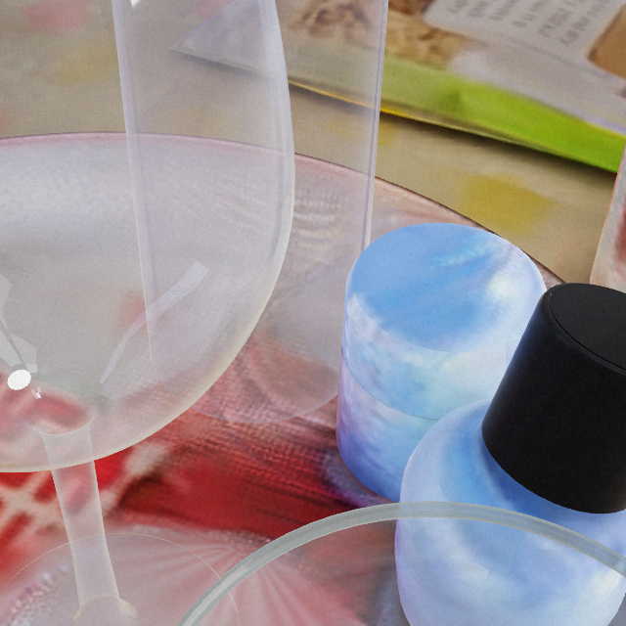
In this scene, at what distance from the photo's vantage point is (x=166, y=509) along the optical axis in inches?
11.21

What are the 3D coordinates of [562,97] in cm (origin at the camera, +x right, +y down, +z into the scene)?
(9.3, -8.1, 41.4)

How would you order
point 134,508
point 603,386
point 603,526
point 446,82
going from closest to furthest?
1. point 603,386
2. point 603,526
3. point 134,508
4. point 446,82

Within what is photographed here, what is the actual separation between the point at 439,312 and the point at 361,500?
6.2cm

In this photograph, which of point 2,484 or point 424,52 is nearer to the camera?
point 2,484

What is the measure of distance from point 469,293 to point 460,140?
0.168m

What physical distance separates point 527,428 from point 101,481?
5.00 inches

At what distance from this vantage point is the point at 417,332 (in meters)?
0.251

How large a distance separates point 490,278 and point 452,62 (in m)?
0.185

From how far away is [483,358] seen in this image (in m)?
0.250

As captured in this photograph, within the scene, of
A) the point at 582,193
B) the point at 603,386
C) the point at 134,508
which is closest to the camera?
the point at 603,386

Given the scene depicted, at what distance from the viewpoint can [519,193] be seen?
392 mm

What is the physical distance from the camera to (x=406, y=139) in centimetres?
41.4

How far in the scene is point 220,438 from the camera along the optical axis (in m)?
0.302

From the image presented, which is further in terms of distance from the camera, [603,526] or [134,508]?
[134,508]

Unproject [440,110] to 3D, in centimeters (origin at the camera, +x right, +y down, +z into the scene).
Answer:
(4.8, -7.6, 41.6)

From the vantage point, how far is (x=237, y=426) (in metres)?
0.305

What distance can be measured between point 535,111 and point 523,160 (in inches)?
0.77

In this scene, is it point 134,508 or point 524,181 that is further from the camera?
point 524,181

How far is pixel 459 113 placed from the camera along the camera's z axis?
41.4 cm

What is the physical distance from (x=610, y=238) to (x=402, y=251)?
0.089 meters

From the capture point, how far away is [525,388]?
21.1 centimetres

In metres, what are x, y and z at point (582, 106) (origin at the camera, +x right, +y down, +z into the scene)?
(0.100, -0.077, 0.411)
